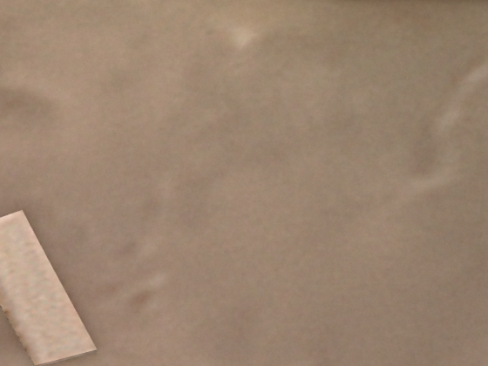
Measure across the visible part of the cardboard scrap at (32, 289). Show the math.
True size ≈ 2.4 cm
Edge pixels: (0, 306), (57, 276)
Apparent size = √((57 - 0)² + (306 - 276)²) = 64 px
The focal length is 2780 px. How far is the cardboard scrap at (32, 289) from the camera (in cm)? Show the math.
Distance from the camera = focal length × true size / apparent size = 2780 × 2.4 / 64 = 104.2 cm
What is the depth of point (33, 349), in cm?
101.0
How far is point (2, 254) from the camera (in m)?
1.034
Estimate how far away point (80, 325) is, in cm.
101.5
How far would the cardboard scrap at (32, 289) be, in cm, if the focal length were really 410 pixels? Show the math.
Distance from the camera = focal length × true size / apparent size = 410 × 2.4 / 64 = 15.4 cm
